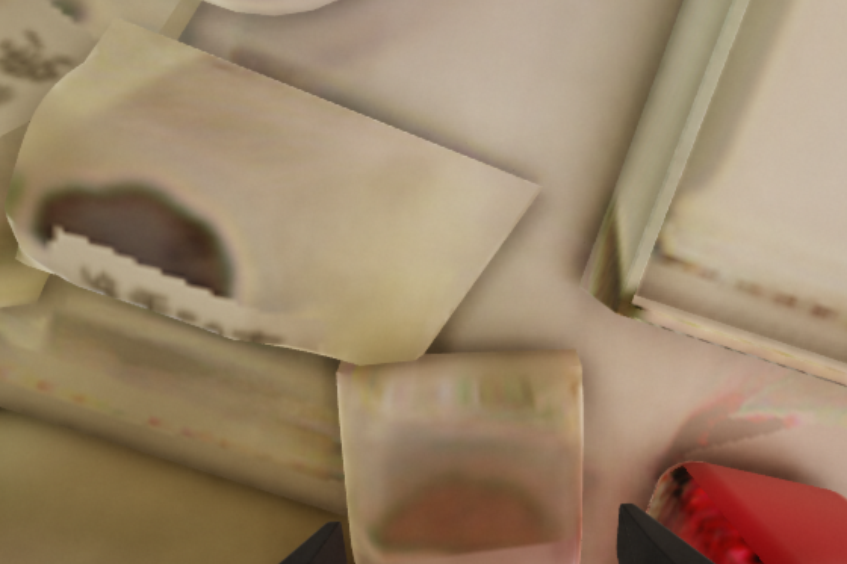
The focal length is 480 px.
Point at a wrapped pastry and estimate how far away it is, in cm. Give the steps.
Position in the image: (428, 481)
Endpoints: (345, 481), (582, 472)
Size in the image = √((582 - 345)² + (481 - 472)²) = 237 px
Actual size ≈ 6.8 cm
Depth = focal length · actual size / size in the image = 480 · 6.8 / 237 = 13.8 cm
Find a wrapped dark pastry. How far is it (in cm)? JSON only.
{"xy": [158, 177], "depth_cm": 11.7}
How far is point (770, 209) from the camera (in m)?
0.152
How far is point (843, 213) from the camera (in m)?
0.153
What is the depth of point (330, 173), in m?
0.129
